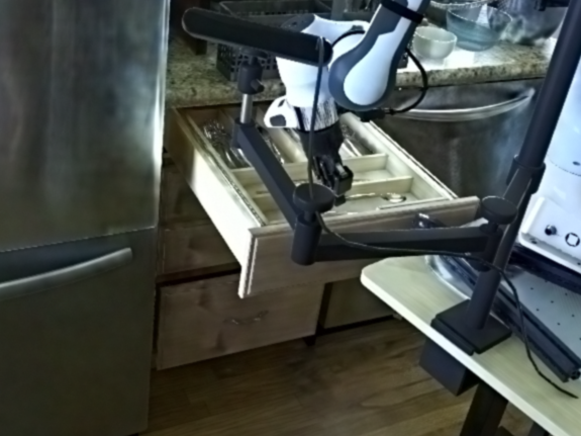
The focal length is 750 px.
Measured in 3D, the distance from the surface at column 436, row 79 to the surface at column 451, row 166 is 1.0 feet.
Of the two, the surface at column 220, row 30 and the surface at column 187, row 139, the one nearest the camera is the surface at column 220, row 30.
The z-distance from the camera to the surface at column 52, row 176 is 4.4 feet.
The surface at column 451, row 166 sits 6.7 feet from the camera.
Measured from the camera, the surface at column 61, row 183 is 4.5 feet away.
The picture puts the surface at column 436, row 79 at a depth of 6.0 feet.
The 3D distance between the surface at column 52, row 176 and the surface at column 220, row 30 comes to 2.1 feet.
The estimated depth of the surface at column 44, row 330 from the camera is 5.0 feet.
